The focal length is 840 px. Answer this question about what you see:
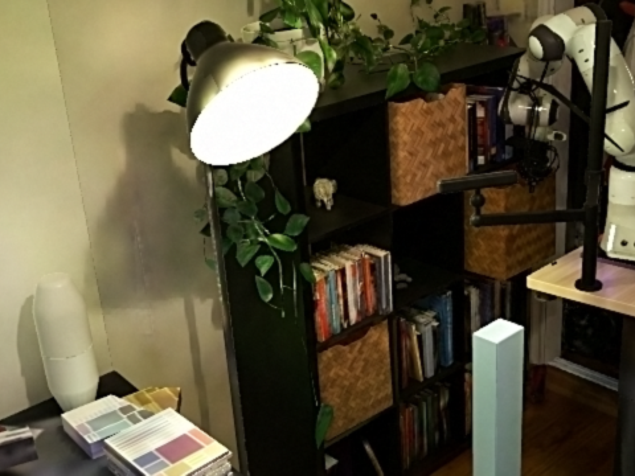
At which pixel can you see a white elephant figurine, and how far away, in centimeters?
[320, 195], 260.5 centimeters

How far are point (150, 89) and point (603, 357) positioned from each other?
2.455 meters

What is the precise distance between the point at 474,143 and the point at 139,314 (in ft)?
4.118

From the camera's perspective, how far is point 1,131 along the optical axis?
212.9 cm

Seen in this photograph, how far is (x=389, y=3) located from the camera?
9.752 feet

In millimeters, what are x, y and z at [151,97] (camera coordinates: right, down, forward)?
(-482, -409, 2405)

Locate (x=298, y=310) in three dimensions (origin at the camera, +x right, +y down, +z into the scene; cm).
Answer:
(-5.7, 21.4, 247.7)

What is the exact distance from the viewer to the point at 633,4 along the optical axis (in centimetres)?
324.3

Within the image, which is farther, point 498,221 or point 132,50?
point 132,50

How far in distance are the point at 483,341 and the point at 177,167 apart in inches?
41.84

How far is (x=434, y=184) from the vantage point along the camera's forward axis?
2676 mm

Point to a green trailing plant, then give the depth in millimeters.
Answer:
[295,25], 2409 millimeters

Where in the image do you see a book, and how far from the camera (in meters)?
(408,458), 3.059 meters

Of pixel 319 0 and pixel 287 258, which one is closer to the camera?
pixel 319 0

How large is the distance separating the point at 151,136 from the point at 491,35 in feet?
4.652

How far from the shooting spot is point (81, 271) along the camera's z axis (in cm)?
238.2

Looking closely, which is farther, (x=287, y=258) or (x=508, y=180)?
(x=287, y=258)

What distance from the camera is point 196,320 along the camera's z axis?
2712 millimetres

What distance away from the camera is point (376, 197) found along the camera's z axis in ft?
8.642

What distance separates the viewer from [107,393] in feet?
7.861
